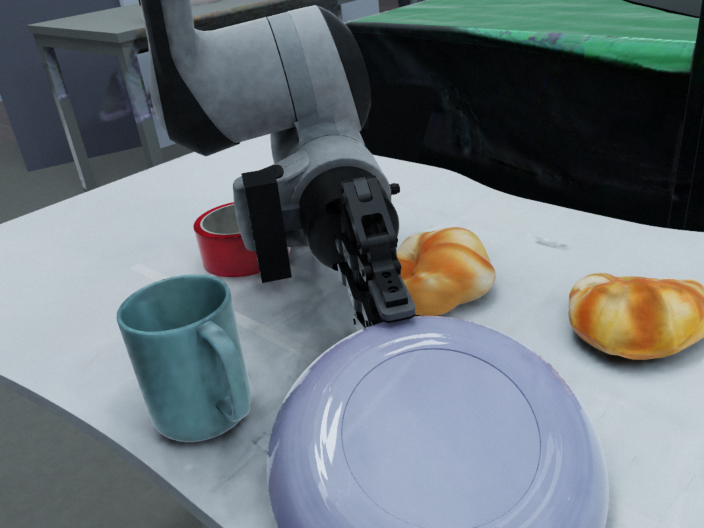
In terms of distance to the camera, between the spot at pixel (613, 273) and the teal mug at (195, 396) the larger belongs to the spot at pixel (613, 273).
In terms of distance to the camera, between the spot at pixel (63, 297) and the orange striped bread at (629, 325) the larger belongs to the spot at pixel (63, 297).
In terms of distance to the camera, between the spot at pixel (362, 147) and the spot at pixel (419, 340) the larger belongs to the spot at pixel (362, 147).
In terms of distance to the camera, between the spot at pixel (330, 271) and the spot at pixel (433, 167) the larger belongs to the spot at pixel (433, 167).
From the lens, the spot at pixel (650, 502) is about 39 centimetres away.
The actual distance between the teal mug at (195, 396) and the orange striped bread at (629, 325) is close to 31 centimetres.
